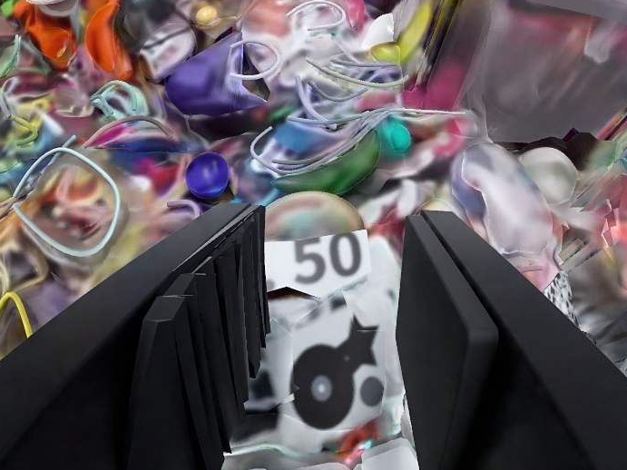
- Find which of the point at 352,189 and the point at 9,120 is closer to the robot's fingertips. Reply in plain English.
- Comparing the point at 352,189 with the point at 9,120, the fingertips are nearer to the point at 352,189.
